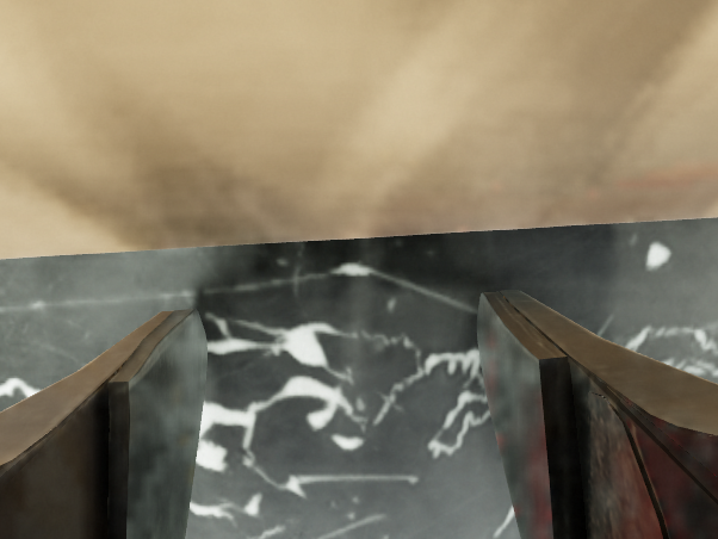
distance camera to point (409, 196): 0.103 metres.
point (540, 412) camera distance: 0.109 metres.
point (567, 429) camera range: 0.108 metres.
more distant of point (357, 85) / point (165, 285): Point (165, 285).
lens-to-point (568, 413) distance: 0.108 metres.
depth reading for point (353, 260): 0.158 metres.
